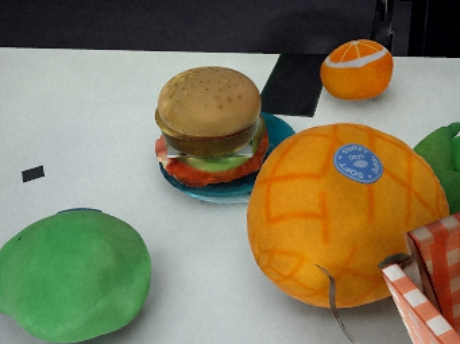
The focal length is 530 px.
Measured across, the toy hamburger located at (232, 138) comes to 64 mm.
The span of the green toy pear located at (101, 293) from edge to edge is 70 mm.
The green toy pear located at (101, 293) is at a depth of 232 mm.
